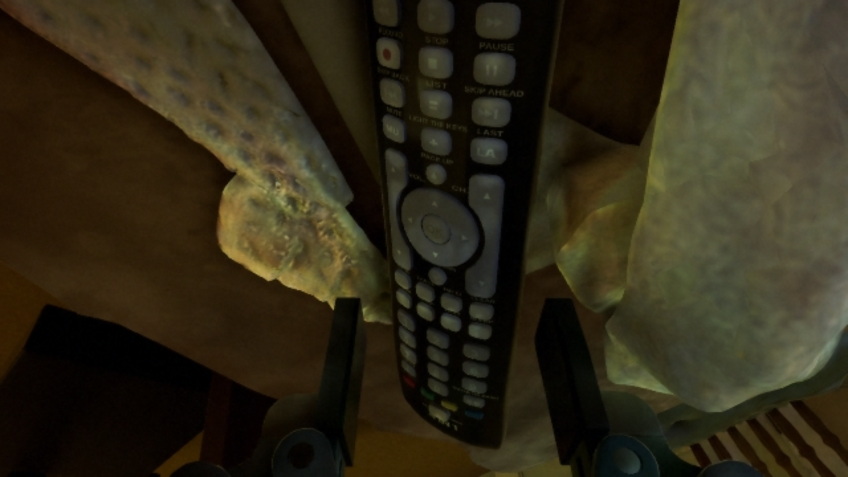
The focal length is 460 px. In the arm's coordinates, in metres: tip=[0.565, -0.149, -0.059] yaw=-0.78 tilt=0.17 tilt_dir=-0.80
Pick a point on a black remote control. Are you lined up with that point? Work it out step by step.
Black remote control: pixel (437, 171)
Going straight down, the gripper lands at: (444, 281)
Offset right in the picture ≈ -0.002 m
Offset up in the picture ≈ 0.037 m
Picture right, in the arm's axes = (cos(yaw), sin(yaw)) = (cos(-0.78), sin(-0.78)) = (0.711, -0.703)
Picture up, in the arm's axes = (-sin(yaw), cos(yaw)) = (0.703, 0.711)
Move = offset right × picture right + offset up × picture up = -0.002 × (0.711, -0.703) + 0.037 × (0.703, 0.711) = (0.025, 0.028) m
New position = tip + move = (0.565, -0.149) + (0.025, 0.028) = (0.590, -0.121) m
Length of the move = √(0.025² + 0.028²) = 0.038 m
Lined up (within 0.02 m)? 0.038 ≥ 0.02, so no
